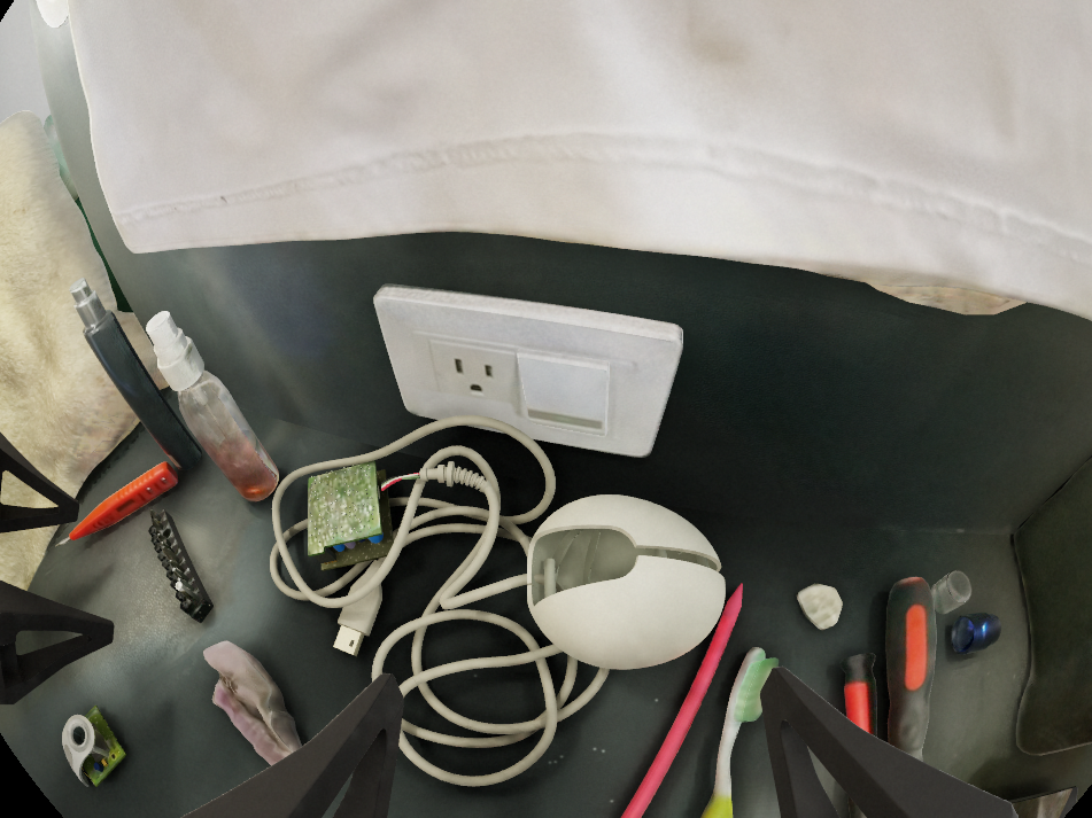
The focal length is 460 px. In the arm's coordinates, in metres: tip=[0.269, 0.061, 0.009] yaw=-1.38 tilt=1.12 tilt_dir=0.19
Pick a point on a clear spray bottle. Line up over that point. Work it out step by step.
Clear spray bottle: pixel (209, 397)
Going straight down, the gripper lands at: (577, 716)
Offset right in the picture ~ -0.186 m
Offset up in the picture ~ 0.113 m
Picture right, in the arm's axes = (cos(yaw), sin(yaw)) = (cos(-1.38), sin(-1.38)) = (0.190, -0.982)
Picture up, in the arm's axes = (-sin(yaw), cos(yaw)) = (0.982, 0.190)
Move = offset right * picture right + offset up * picture up = -0.186 * (0.190, -0.982) + 0.113 * (0.982, 0.190) = (0.076, 0.204) m
Goal = tip + move = (0.269, 0.061) + (0.076, 0.204) = (0.345, 0.265) m
Distance to move = sqrt(0.076**2 + 0.204**2) = 0.218 m
Lined up before moving (within 0.02 m)? 0.218 >= 0.02, so no
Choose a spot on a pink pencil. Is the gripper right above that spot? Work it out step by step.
Pink pencil: pixel (680, 730)
Going straight down, the gripper lands at: (577, 716)
Offset right in the picture ~ 0.044 m
Offset up in the picture ~ -0.010 m
Picture right, in the arm's axes = (cos(yaw), sin(yaw)) = (cos(-1.38), sin(-1.38)) = (0.190, -0.982)
Picture up, in the arm's axes = (-sin(yaw), cos(yaw)) = (0.982, 0.190)
Move = offset right * picture right + offset up * picture up = 0.044 * (0.190, -0.982) + (-0.010) * (0.982, 0.190) = (-0.001, -0.045) m
Goal = tip + move = (0.269, 0.061) + (-0.001, -0.045) = (0.268, 0.016) m
Distance to move = sqrt((-0.001)**2 + (-0.045)**2) = 0.045 m
Lined up (within 0.02 m)? 0.045 >= 0.02, so no
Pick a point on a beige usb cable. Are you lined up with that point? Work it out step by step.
Beige usb cable: pixel (359, 613)
Going straight down, the gripper lands at: (577, 716)
Offset right in the picture ~ -0.104 m
Offset up in the picture ~ 0.041 m
Picture right, in the arm's axes = (cos(yaw), sin(yaw)) = (cos(-1.38), sin(-1.38)) = (0.190, -0.982)
Picture up, in the arm's axes = (-sin(yaw), cos(yaw)) = (0.982, 0.190)
Move = offset right * picture right + offset up * picture up = -0.104 * (0.190, -0.982) + 0.041 * (0.982, 0.190) = (0.021, 0.110) m
Goal = tip + move = (0.269, 0.061) + (0.021, 0.110) = (0.290, 0.171) m
Distance to move = sqrt(0.021**2 + 0.110**2) = 0.112 m
Lined up (within 0.02 m)? 0.112 >= 0.02, so no
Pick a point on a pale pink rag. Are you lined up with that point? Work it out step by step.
Pale pink rag: pixel (250, 690)
Going straight down, the gripper lands at: (577, 716)
Offset right in the picture ~ -0.153 m
Offset up in the picture ~ -0.012 m, after correcting for the viewing angle (in raw pixels, the point is above the landing spot)
Picture right, in the arm's axes = (cos(yaw), sin(yaw)) = (cos(-1.38), sin(-1.38)) = (0.190, -0.982)
Picture up, in the arm's axes = (-sin(yaw), cos(yaw)) = (0.982, 0.190)
Move = offset right * picture right + offset up * picture up = -0.153 * (0.190, -0.982) + (-0.012) * (0.982, 0.190) = (-0.041, 0.148) m
Goal = tip + move = (0.269, 0.061) + (-0.041, 0.148) = (0.228, 0.209) m
Distance to move = sqrt((-0.041)**2 + 0.148**2) = 0.154 m
Lined up (within 0.02 m)? 0.154 >= 0.02, so no
